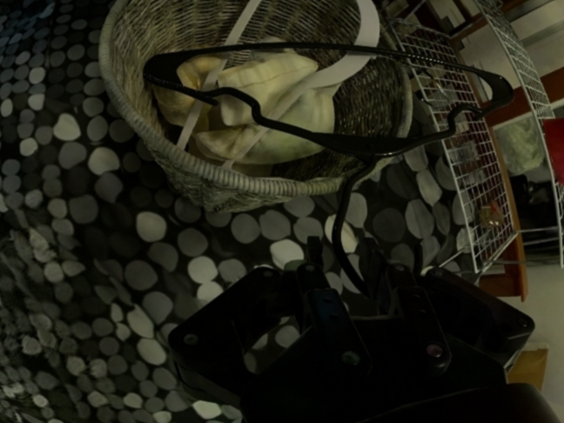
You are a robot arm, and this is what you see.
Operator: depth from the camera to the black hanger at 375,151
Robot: 18.9 cm
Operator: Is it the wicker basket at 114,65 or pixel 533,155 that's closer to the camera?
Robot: The wicker basket at 114,65
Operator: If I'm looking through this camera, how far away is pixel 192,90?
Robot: 21.3 cm
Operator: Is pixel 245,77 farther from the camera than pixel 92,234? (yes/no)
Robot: No
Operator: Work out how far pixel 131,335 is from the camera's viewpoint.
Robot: 31.3 cm
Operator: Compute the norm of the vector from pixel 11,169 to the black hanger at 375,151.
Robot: 45.6 cm
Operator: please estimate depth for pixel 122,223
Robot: 33.8 cm
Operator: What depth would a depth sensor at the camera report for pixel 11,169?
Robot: 26.2 cm
